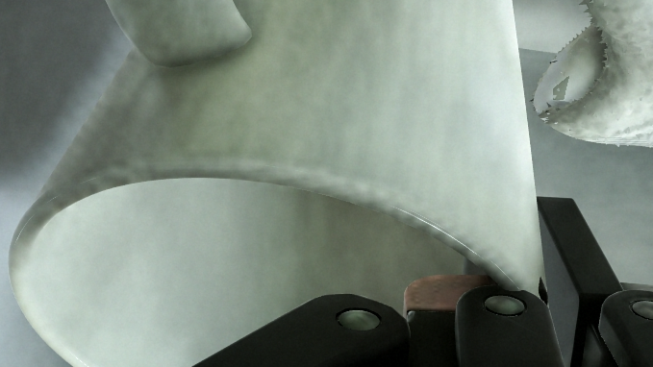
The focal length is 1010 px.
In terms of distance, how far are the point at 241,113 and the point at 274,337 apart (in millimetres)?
29

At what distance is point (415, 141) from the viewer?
129 millimetres

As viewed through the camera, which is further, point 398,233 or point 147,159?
point 398,233

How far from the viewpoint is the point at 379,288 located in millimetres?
199

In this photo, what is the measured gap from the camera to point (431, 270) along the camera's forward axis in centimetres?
19.3

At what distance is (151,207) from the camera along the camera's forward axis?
191 millimetres

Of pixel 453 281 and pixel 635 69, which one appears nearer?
pixel 453 281

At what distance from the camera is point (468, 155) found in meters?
0.13

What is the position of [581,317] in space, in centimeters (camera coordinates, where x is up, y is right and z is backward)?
(-1.8, 3.4, -13.5)

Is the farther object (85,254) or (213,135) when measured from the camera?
(85,254)

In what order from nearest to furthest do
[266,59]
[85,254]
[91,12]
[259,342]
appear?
[259,342] < [266,59] < [85,254] < [91,12]

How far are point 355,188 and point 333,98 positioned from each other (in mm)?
16

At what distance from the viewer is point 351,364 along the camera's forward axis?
0.370 feet

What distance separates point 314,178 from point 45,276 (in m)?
0.06

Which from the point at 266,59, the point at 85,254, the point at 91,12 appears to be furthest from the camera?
the point at 91,12

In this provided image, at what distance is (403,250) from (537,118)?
0.272ft

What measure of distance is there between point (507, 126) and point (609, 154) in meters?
0.12

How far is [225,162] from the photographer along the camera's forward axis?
120 millimetres

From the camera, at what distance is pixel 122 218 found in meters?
0.18

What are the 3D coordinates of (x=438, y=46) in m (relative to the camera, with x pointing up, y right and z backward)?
(0.020, 0.016, -0.147)

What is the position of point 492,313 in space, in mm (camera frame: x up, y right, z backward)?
(-16, 20, -123)

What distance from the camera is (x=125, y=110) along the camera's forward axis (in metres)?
0.14
